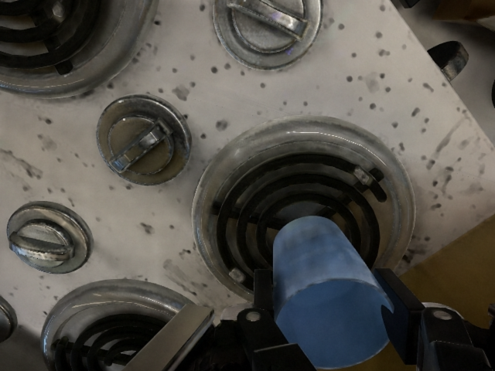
Q: how far in front of the tool tip is the stove knob at <42, 247>, along the approach
In millimeters, please. Just the number.
A: 51
Q: Give me the side offset to the stove knob at <42, 247>, measured from the fingertips. In millimeters, please.
A: 159 to the left
